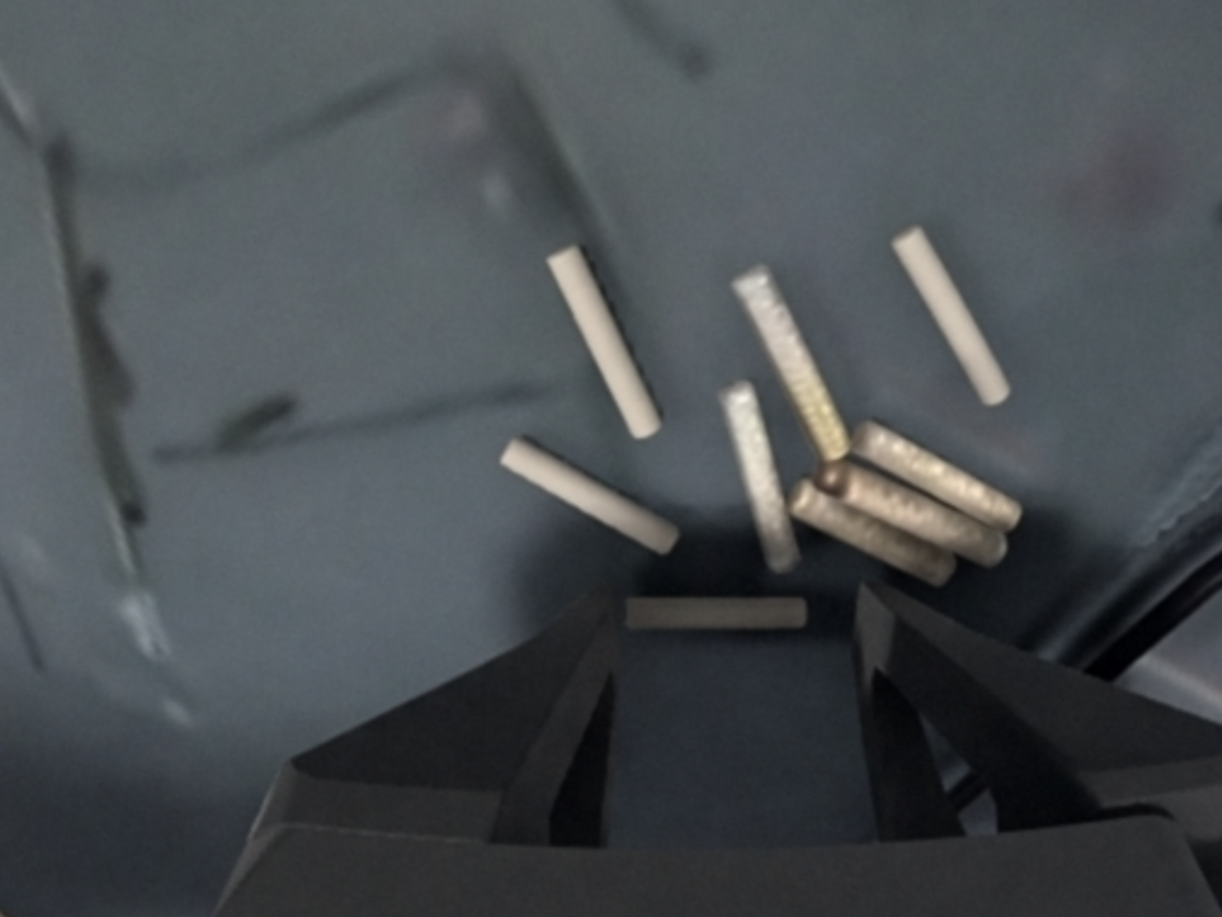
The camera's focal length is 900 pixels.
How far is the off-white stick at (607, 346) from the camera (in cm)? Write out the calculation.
Real size ≈ 2.8 cm
Endpoints: (560, 249), (651, 435)
Size in pixels = √((651 - 560)² + (435 - 249)²) = 207 px
Distance = focal length · real size / size in pixels = 900 · 2.8 / 207 = 12.2 cm
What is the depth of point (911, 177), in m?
0.11
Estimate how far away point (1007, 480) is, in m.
0.13
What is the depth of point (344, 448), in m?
0.13
